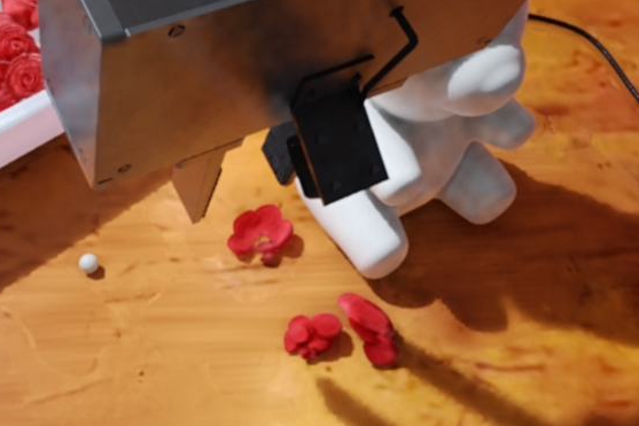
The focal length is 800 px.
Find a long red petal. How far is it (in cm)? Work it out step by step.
Pixel: (361, 316)
Edge pixels: (354, 294), (392, 363)
Size in pixels = sqrt((392 - 354)^2 + (363 - 294)^2) = 79 px
Real size ≈ 4.5 cm
Distance = focal length * real size / size in pixels = 800 * 4.5 / 79 = 45.6 cm
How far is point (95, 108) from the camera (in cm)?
20.7
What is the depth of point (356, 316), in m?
0.463
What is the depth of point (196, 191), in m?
0.337
